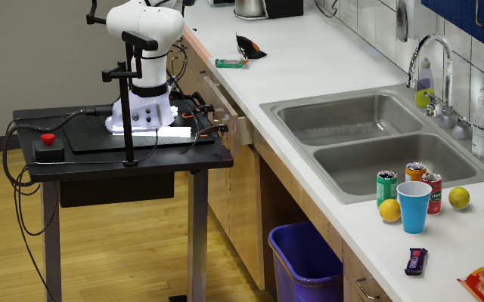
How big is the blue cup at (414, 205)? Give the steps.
Actual size ≈ 14.0 cm
Opposite edges: (414, 181), (414, 233)
Size in the image = 233 − 181 = 52 px
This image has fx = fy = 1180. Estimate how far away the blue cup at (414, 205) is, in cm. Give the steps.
Depth = focal length × actual size ÷ size in the image = 1180 × 14.0 ÷ 52 = 317.7 cm
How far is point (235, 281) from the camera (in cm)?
464.8
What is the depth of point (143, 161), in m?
3.618
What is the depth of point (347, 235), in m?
3.138
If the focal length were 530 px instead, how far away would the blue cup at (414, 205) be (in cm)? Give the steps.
Depth = focal length × actual size ÷ size in the image = 530 × 14.0 ÷ 52 = 142.7 cm
